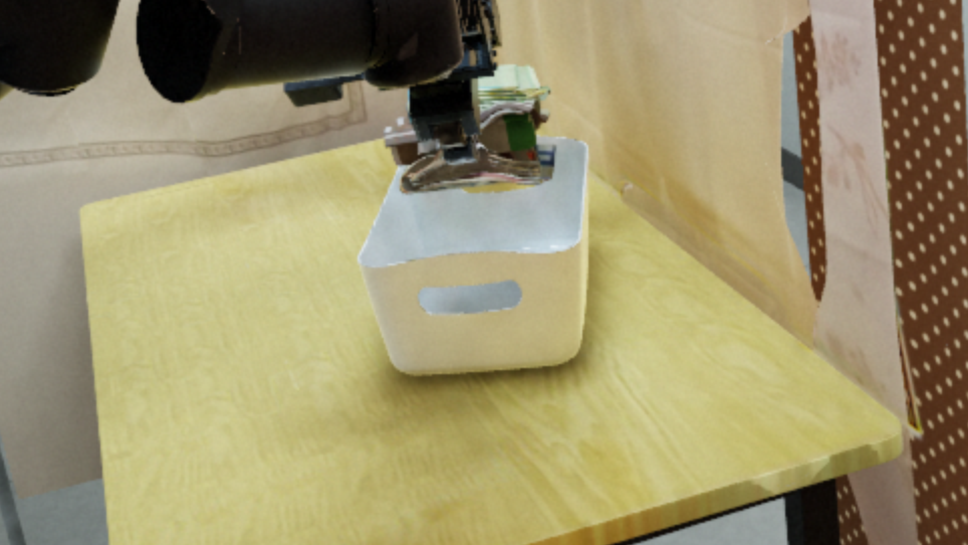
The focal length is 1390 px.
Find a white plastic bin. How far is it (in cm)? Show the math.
Location: (454, 304)
Opposite edges: (359, 254), (588, 254)
Size in the image = 588 - 359 = 229 px
Real size ≈ 20.8 cm
Depth = focal length · real size / size in the image = 1390 · 20.8 / 229 = 126.3 cm
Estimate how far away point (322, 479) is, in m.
1.113
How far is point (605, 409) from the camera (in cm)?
115.5
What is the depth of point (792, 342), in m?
1.217
